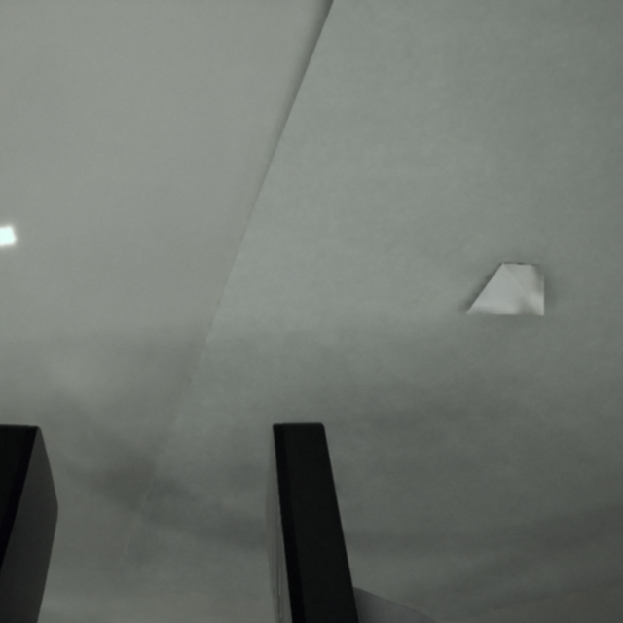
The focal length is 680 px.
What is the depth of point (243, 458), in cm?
18.5
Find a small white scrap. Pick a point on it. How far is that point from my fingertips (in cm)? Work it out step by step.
Where the fingertips would meet: at (161, 459), depth: about 10.2 cm
Small white scrap: at (514, 282), depth: about 14.4 cm
Forward = object depth - fingertip depth = 14.4 - 10.2 = 4.2 cm
Right of the fingertips: about 7.1 cm
Down from the fingertips: about -2.8 cm
Straight-line distance = sqrt(forward^2 + right^2 + down^2) = sqrt(4.2^2 + 7.1^2 + (-2.8)^2) = 8.7 cm
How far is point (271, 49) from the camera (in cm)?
11.8
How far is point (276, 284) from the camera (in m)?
0.15
